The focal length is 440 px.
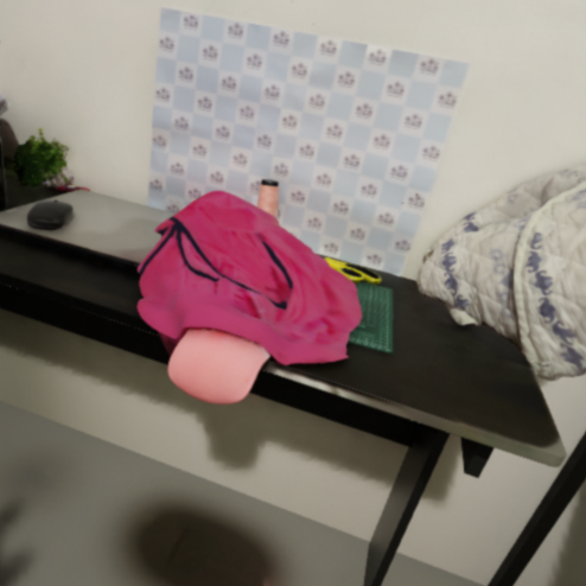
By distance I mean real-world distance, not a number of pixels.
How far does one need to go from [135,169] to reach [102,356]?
20.41 inches

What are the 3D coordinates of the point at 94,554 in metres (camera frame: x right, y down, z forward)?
(-0.456, 0.600, 1.015)

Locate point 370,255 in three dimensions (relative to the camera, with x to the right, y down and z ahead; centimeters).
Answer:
(15.2, -7.3, 87.3)

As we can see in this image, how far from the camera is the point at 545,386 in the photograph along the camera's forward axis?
87.8 cm

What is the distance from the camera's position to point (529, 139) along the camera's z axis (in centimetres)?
74.3

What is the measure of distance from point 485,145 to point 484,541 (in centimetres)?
91.2

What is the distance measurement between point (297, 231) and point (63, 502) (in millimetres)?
901

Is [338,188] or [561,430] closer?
[338,188]

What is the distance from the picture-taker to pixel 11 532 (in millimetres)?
1025

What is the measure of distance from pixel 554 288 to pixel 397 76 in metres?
0.433

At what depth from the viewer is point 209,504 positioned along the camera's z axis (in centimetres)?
118.2

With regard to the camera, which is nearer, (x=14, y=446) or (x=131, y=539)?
(x=131, y=539)

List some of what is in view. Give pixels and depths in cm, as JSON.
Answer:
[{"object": "pink garment", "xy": [182, 281], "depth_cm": 58.5}, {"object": "small green plant", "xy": [43, 163], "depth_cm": 89.2}, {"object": "light pink cloth", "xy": [198, 373], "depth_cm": 49.4}, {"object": "black computer mouse", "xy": [46, 211], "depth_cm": 71.9}]

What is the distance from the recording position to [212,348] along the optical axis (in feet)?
1.653

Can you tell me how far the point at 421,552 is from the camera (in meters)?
1.138

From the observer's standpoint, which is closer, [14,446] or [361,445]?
[361,445]

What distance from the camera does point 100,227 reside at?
0.764m

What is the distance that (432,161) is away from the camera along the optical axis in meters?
0.789
